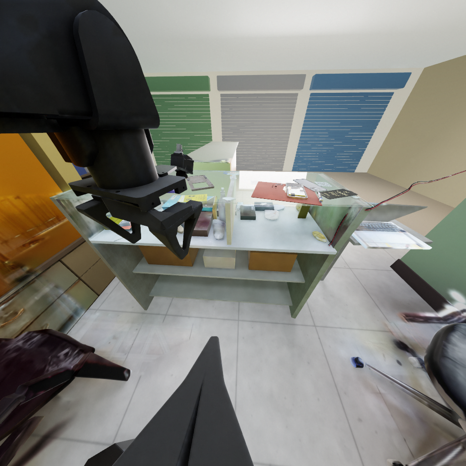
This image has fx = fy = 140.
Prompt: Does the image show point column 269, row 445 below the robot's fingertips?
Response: yes

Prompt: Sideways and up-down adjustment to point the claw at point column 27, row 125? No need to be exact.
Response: 4 inches to the left, 5 inches up

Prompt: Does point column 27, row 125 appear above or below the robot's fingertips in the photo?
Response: above

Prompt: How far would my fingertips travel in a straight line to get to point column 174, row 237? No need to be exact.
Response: 4 inches

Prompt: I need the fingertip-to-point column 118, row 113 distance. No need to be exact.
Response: 7 inches

